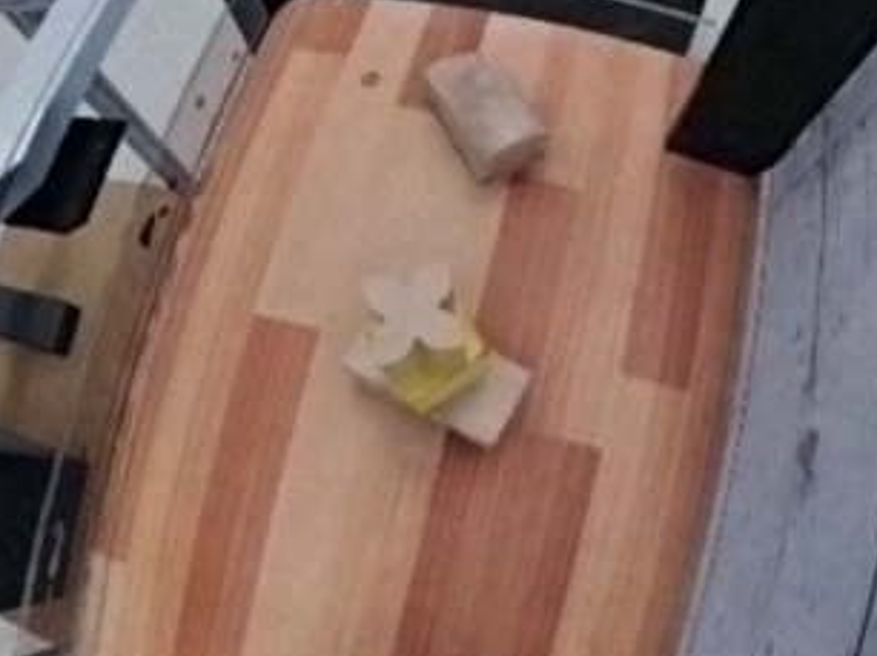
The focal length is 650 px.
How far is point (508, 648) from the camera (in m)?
0.236
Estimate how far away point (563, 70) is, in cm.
27.0
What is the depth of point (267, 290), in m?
0.257
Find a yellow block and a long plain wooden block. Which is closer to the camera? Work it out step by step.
Yellow block: at (442, 382), depth ≈ 19.1 cm
Long plain wooden block: at (468, 411), depth ≈ 21.9 cm
Compare the depths: 19.1 < 21.9
Closer to the camera: yellow block
